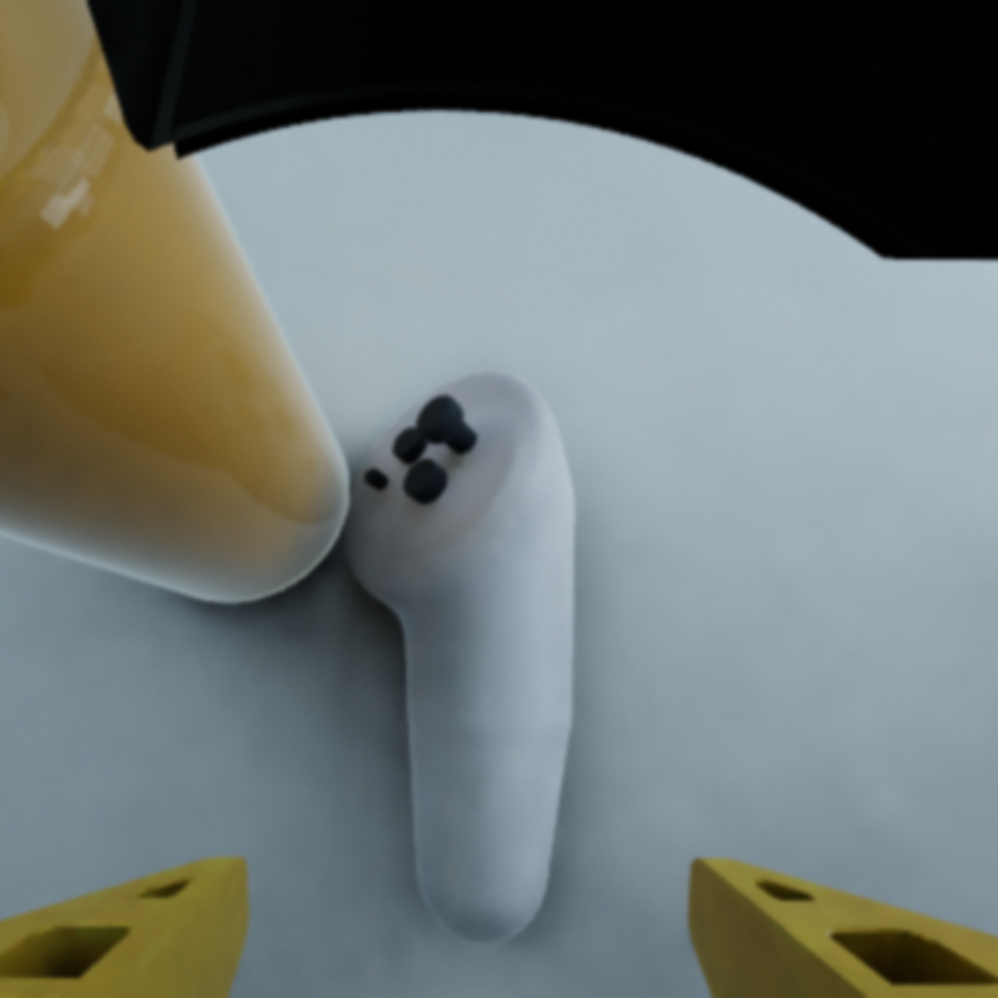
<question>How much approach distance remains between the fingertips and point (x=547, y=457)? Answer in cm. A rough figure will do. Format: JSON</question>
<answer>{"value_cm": 4}</answer>
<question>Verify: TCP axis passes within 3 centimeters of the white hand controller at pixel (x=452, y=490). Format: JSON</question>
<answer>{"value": false}</answer>
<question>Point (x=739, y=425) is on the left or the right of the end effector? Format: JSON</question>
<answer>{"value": "right"}</answer>
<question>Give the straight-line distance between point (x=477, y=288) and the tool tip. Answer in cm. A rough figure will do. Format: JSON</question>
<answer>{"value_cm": 17}</answer>
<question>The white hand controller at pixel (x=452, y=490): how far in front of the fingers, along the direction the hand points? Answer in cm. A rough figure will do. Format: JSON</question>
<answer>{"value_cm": 5}</answer>
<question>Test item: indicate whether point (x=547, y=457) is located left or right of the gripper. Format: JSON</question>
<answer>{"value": "right"}</answer>
